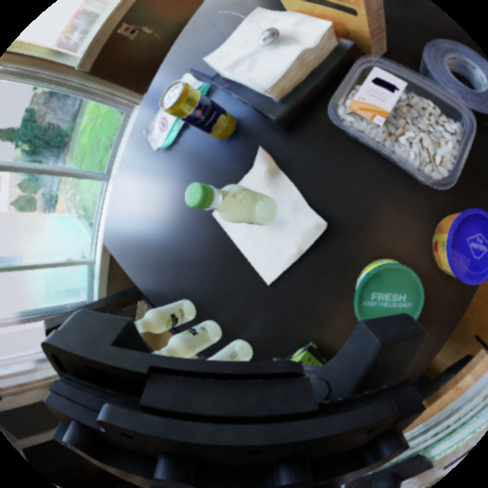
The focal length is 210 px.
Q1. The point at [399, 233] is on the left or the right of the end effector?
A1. Right.

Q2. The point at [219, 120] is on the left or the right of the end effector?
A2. Left.

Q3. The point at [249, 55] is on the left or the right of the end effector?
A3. Right.

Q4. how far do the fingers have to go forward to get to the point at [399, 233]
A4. 5 in.

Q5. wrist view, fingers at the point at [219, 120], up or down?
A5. Up.

